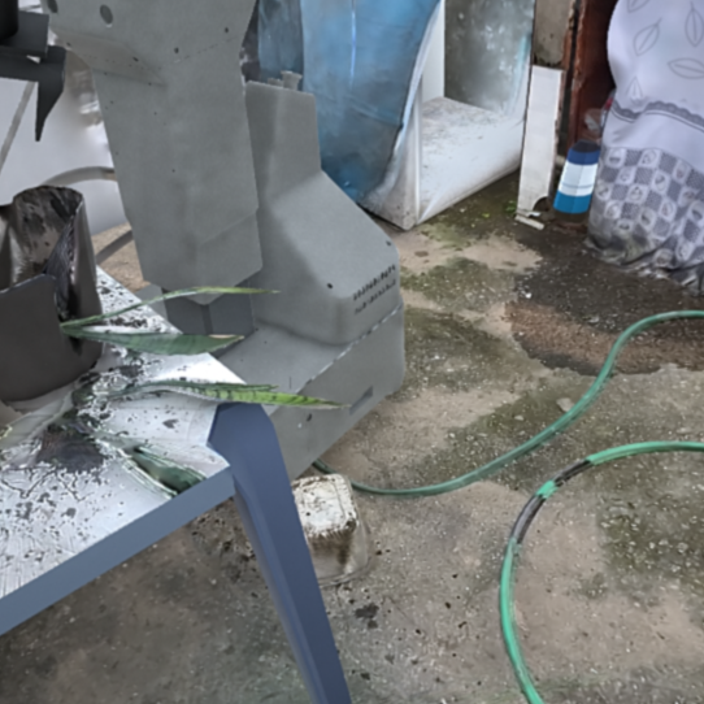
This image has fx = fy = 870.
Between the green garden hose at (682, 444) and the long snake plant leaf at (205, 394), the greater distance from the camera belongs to the green garden hose.
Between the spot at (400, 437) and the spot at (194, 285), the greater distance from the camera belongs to the spot at (400, 437).
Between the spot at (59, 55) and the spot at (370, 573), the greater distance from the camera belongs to the spot at (370, 573).
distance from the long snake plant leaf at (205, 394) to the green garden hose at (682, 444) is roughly 111cm
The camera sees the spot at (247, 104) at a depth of 158cm.
